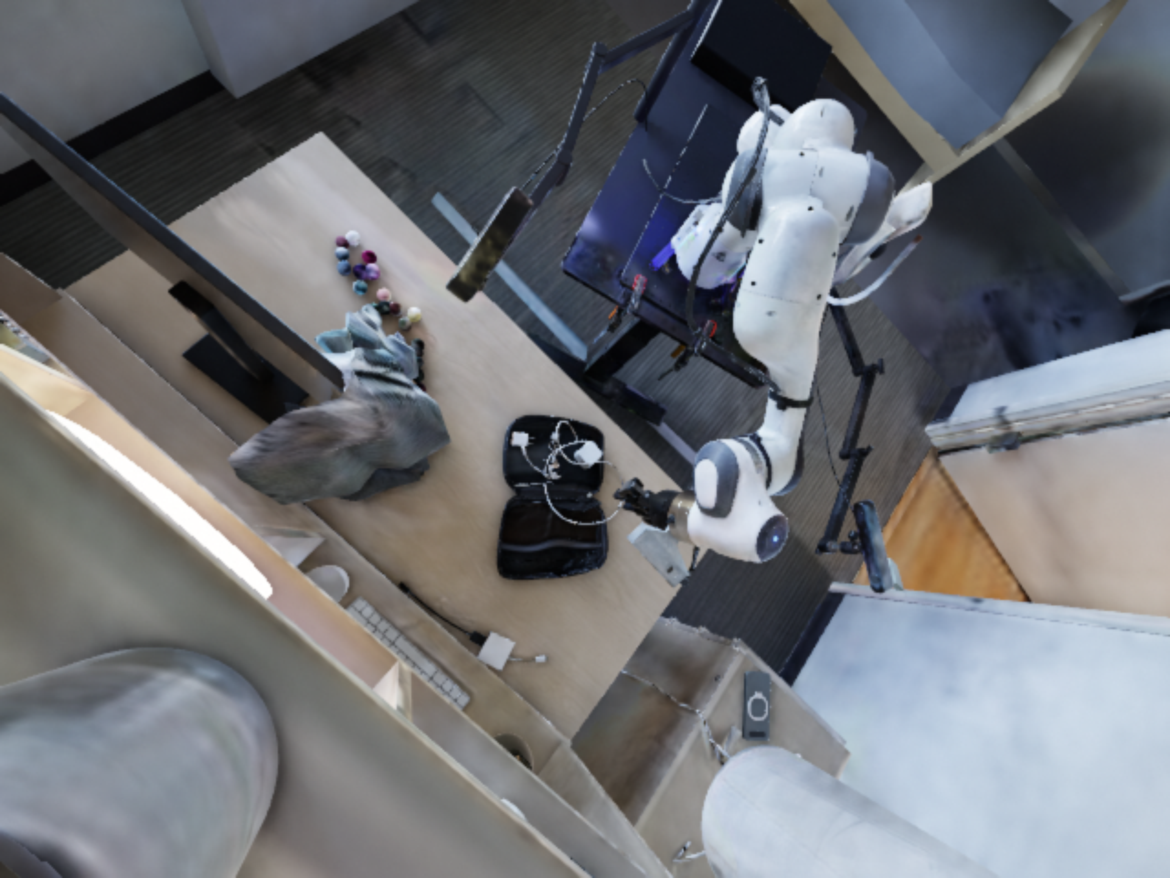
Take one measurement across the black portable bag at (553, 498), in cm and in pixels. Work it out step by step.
Real size ≈ 33.6 cm
Edge pixels: (553, 415), (553, 577)
Size in the image = 577 − 415 = 162 px
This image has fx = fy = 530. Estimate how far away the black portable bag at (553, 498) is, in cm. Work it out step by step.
Distance from the camera = focal length × real size / size in the image = 530 × 33.6 / 162 = 109.9 cm
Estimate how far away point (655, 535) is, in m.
0.844
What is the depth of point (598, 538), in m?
1.102
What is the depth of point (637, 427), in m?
2.035
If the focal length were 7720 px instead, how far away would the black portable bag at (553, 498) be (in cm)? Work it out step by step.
Distance from the camera = focal length × real size / size in the image = 7720 × 33.6 / 162 = 1601.2 cm
